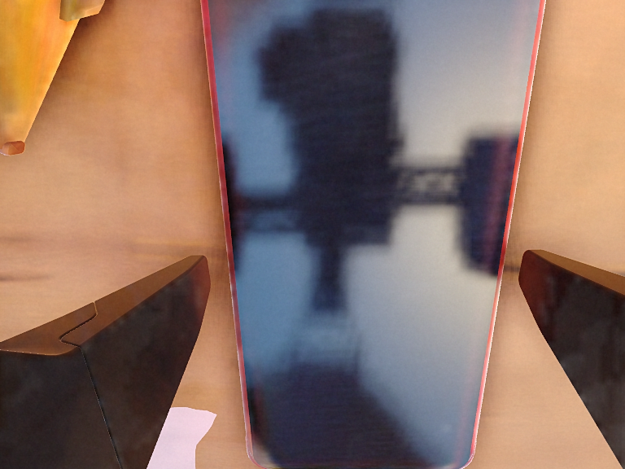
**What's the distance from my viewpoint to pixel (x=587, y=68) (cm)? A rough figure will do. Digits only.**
10

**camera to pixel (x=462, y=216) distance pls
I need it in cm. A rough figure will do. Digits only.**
11

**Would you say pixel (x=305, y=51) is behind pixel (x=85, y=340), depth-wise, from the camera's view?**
Yep.

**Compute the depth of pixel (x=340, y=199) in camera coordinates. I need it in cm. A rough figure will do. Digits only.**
11

